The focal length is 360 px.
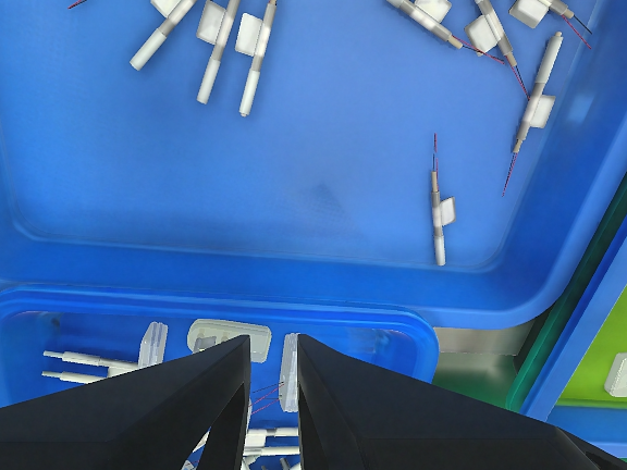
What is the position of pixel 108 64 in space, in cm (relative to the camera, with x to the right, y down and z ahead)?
(-9.6, -7.9, 16.3)

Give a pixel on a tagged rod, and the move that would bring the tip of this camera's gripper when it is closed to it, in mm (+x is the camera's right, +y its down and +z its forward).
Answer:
[442, 212], offset (84, -47, 109)

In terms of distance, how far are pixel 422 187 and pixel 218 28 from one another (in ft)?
0.433

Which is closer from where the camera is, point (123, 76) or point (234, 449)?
point (234, 449)

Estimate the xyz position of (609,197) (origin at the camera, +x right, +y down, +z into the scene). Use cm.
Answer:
(14.6, -1.9, 19.2)

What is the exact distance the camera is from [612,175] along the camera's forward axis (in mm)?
187

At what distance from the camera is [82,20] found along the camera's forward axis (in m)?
0.154

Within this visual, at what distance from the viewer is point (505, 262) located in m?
0.229

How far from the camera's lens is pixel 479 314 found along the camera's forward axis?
0.707 feet

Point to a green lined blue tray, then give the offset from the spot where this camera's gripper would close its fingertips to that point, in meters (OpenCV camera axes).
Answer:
[611, 427], offset (0.212, 0.095, 0.157)

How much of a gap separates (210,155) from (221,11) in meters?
0.065

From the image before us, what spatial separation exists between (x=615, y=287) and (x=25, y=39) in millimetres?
308

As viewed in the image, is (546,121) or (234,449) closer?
(234,449)

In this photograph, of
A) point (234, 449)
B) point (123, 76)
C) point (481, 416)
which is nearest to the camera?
point (481, 416)

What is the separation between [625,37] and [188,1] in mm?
194

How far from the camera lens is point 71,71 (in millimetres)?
162

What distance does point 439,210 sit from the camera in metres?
0.211

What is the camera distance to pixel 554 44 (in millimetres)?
180

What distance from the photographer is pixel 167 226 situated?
0.654 feet
